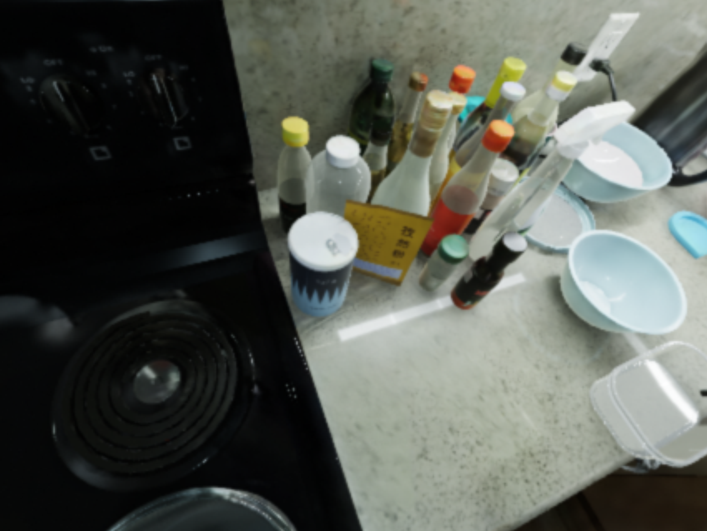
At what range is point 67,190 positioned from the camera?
341 mm

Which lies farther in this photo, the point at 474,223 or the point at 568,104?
the point at 568,104

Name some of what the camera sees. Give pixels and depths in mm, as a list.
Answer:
- light blue bowl [646, 283]: 565 mm
- dark sauce bottle [481, 282]: 476 mm
- clear plastic container [669, 413]: 493 mm
- blue salt can [311, 277]: 410 mm

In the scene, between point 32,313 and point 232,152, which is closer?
point 232,152

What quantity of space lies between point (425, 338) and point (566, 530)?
1.19m

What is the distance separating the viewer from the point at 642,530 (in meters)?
0.93

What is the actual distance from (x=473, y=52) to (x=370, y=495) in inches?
25.93

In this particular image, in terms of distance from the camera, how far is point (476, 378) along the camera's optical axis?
0.49 m

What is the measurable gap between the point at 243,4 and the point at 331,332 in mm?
418

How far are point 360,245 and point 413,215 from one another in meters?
0.10

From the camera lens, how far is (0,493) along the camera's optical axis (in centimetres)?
31.9

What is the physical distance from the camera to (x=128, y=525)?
0.24 m

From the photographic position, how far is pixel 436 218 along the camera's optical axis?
0.52 m

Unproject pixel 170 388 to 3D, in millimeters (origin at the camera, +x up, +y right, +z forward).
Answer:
(-143, -210, 380)

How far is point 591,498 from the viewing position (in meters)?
1.07

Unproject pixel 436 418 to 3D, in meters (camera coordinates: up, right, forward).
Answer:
(-0.212, 0.115, 0.452)

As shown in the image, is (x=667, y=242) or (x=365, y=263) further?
(x=667, y=242)

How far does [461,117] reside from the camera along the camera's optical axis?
58.2 cm
